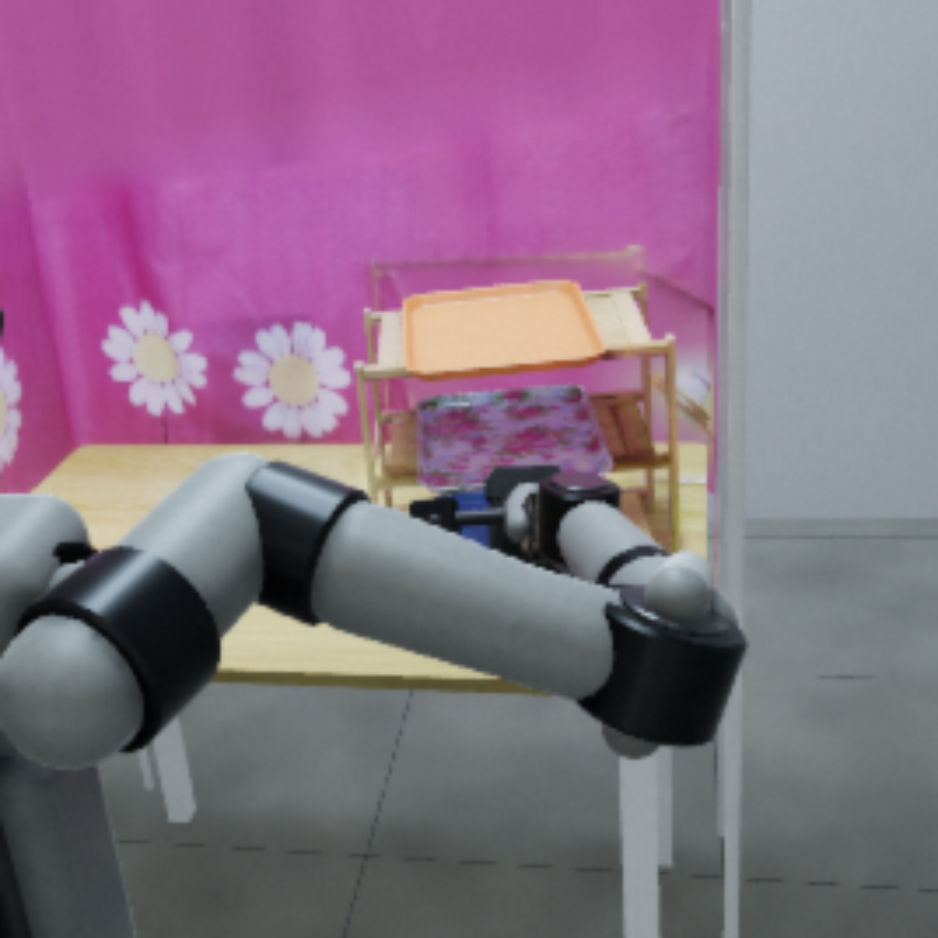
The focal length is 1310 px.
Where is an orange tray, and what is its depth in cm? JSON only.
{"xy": [435, 348], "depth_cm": 154.7}
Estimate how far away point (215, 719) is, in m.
2.742
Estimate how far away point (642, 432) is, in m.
1.598
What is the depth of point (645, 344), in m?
1.476
